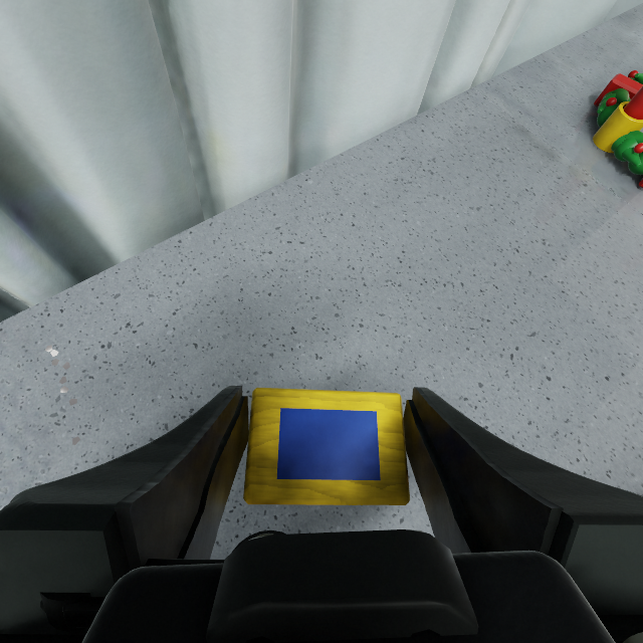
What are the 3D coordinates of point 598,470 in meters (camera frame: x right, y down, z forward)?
(0.142, 0.077, 0.191)

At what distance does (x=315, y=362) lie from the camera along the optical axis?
205 mm

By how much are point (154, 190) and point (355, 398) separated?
18.2 cm

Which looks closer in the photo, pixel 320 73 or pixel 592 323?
pixel 592 323

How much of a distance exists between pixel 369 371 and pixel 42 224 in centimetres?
21.3

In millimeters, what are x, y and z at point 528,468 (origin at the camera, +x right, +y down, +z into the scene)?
(39, 28, 70)

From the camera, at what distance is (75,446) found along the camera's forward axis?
17.7 centimetres

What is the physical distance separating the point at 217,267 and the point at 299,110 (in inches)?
5.85

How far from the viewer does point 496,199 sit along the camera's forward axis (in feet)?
0.88

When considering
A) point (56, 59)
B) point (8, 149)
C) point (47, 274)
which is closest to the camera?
point (56, 59)

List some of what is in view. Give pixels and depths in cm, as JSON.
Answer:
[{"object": "matchbox", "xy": [311, 463], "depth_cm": 10.8}]

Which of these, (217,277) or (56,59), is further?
(217,277)

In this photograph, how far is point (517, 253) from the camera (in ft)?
0.81

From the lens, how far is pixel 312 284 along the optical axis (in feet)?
0.74

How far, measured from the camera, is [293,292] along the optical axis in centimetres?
22.2

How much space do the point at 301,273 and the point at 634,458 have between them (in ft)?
0.68

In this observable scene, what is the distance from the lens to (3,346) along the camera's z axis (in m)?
0.20

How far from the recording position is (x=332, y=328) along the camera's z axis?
214 mm
